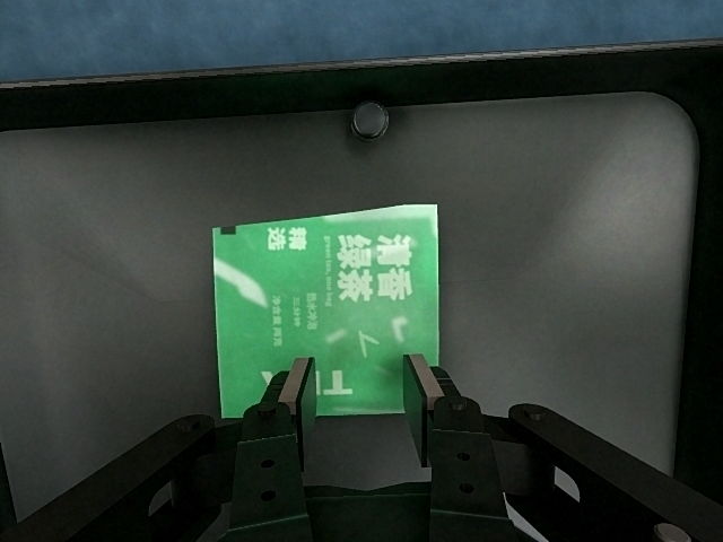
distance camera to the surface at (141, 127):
15.1 cm
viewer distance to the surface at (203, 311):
17.1 cm
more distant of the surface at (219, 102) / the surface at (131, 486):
the surface at (219, 102)
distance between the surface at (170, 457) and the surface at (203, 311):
8.8 cm
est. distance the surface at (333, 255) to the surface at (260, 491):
10.2 cm
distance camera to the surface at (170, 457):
9.0 cm
